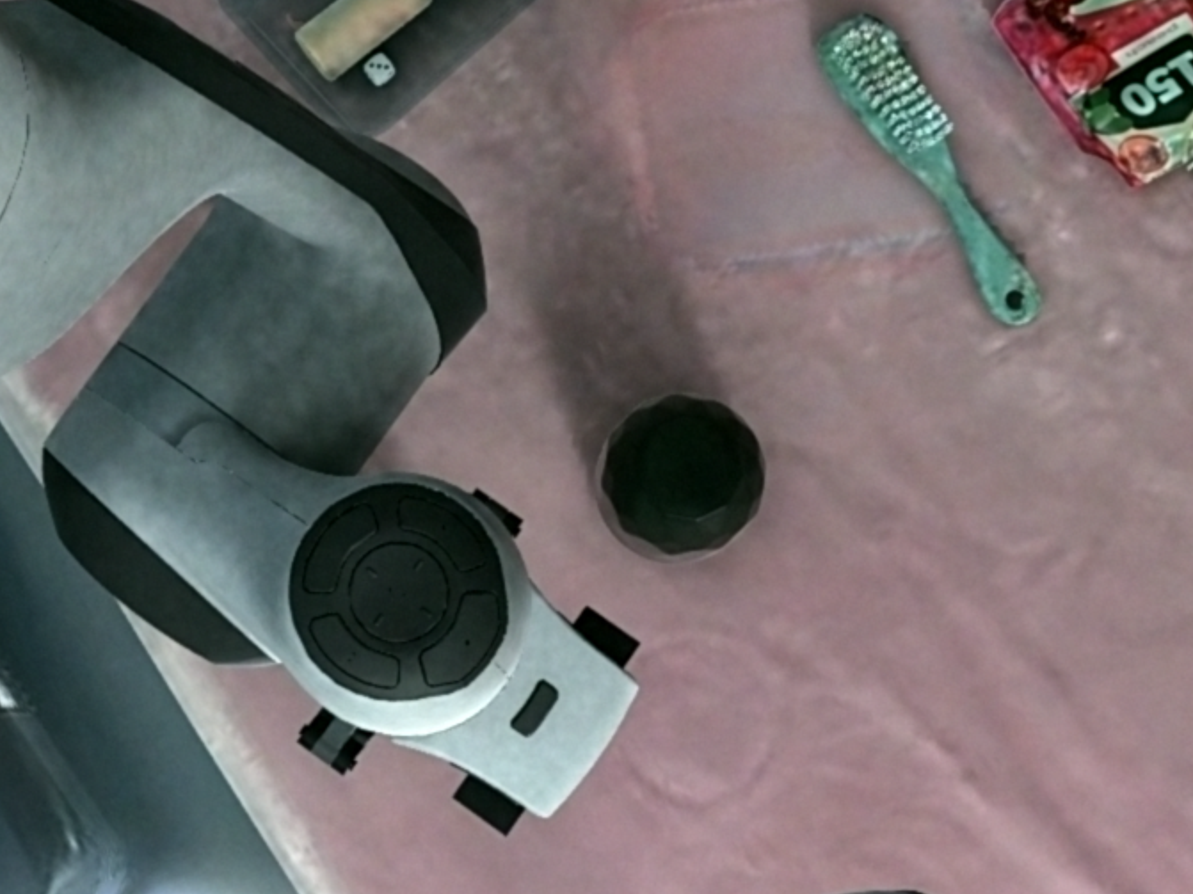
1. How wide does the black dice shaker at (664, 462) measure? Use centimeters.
8.2 cm or so.
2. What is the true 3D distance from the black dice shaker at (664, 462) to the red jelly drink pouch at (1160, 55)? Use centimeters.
Somewhere around 30.3 cm.
